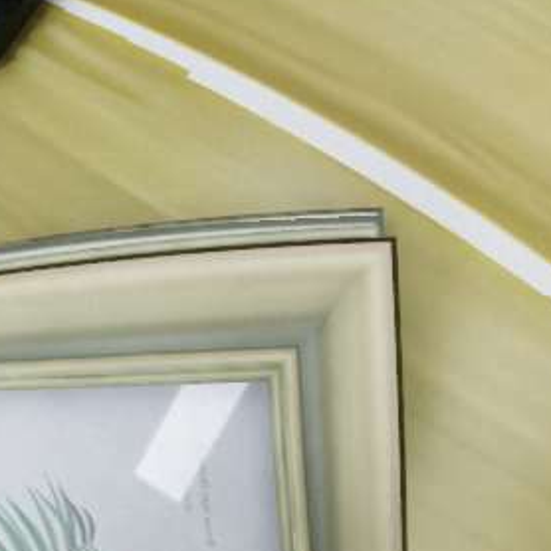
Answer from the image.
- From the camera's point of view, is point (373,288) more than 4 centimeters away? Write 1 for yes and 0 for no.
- 1
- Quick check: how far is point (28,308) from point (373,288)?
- The vector from point (28,308) to point (373,288) has a length of 7.1 centimeters.
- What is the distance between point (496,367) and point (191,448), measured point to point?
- The actual distance between point (496,367) and point (191,448) is close to 10.9 centimeters.
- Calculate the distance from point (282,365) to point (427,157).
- The distance separating point (282,365) and point (427,157) is roughly 10.8 centimeters.
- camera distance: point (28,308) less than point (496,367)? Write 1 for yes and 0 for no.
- 1
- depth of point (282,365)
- The depth of point (282,365) is 10.4 centimeters.
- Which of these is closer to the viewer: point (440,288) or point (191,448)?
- In the comparison between point (440,288) and point (191,448), the closer to the camera is point (191,448).
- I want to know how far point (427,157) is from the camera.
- Seen from the camera, point (427,157) lies at a depth of 18.0 centimeters.
